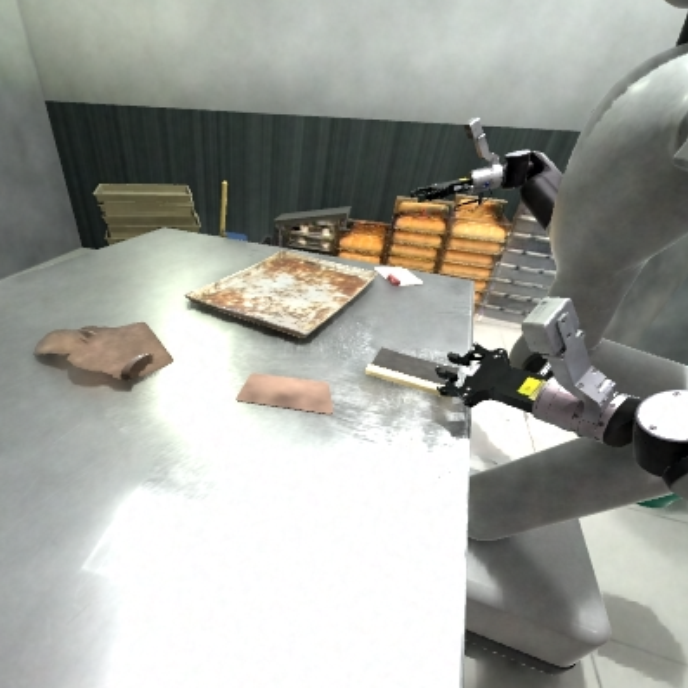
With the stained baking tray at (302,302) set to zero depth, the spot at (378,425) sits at -36.9 centimetres.
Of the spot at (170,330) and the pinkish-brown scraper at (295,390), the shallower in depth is the pinkish-brown scraper at (295,390).
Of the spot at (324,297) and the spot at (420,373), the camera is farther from the spot at (324,297).
